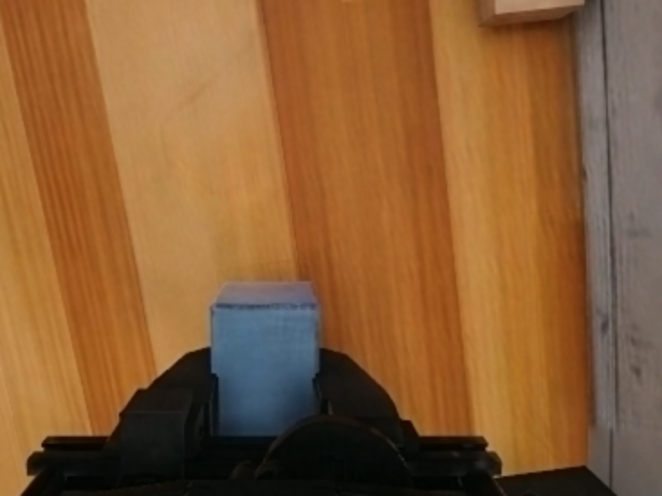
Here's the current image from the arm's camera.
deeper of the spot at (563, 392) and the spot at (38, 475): the spot at (563, 392)
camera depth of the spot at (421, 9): 17.5 centimetres
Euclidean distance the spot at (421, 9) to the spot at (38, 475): 17.9 centimetres
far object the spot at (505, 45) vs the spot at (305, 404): the spot at (505, 45)
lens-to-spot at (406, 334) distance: 19.2 centimetres
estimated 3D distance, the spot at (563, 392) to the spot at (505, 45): 13.4 centimetres
